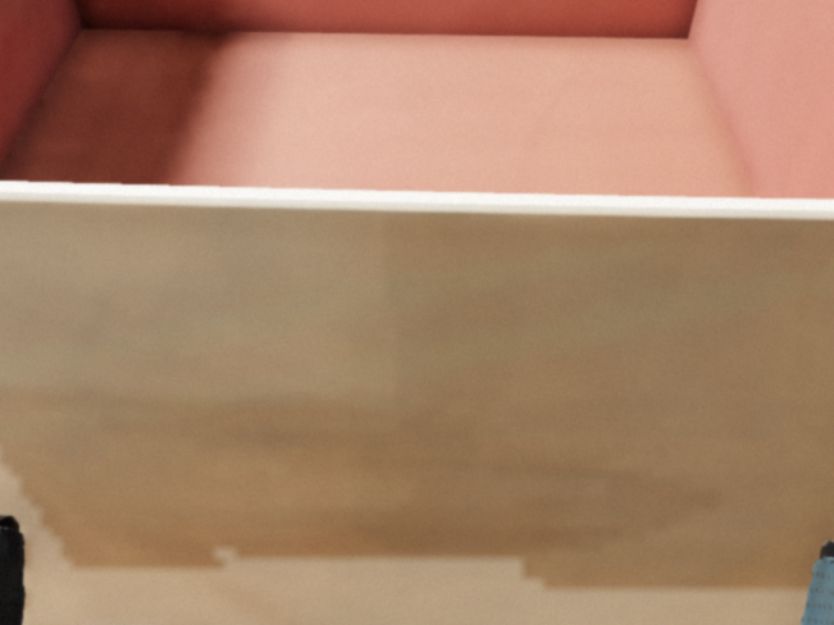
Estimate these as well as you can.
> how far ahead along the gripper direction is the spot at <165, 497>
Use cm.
About 0.7 centimetres
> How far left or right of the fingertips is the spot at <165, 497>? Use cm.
Left by 2.9 centimetres
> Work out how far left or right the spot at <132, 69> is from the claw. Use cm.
Left by 8.6 centimetres
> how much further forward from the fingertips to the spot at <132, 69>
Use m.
About 0.174 metres
